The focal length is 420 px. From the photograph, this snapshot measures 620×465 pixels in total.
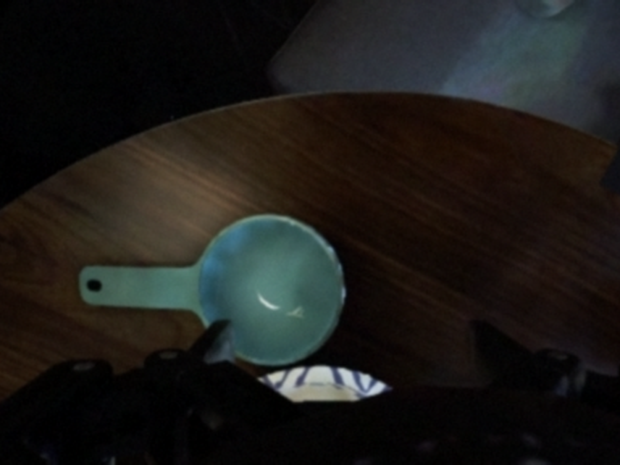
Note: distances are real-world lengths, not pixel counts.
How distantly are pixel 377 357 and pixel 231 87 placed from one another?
3.945ft

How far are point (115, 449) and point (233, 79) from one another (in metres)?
1.334

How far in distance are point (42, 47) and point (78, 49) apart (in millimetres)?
105

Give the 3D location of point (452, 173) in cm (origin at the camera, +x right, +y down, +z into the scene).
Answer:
(9.0, -3.7, 26.4)

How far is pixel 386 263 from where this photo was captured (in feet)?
0.872

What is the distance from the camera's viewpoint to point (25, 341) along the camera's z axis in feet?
0.862

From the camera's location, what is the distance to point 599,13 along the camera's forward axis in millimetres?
971

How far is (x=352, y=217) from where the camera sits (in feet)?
0.865

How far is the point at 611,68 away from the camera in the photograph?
97.8 centimetres

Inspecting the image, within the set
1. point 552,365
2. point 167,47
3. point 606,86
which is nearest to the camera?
point 552,365

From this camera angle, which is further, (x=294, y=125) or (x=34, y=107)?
(x=34, y=107)

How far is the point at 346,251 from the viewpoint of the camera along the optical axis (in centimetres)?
26.5

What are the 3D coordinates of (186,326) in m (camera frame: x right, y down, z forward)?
(-0.076, 0.059, 0.265)

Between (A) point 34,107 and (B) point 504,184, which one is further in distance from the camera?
(A) point 34,107

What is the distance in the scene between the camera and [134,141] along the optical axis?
25.8 cm

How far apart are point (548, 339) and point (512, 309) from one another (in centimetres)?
3.2

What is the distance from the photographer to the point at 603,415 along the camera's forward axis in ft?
0.094
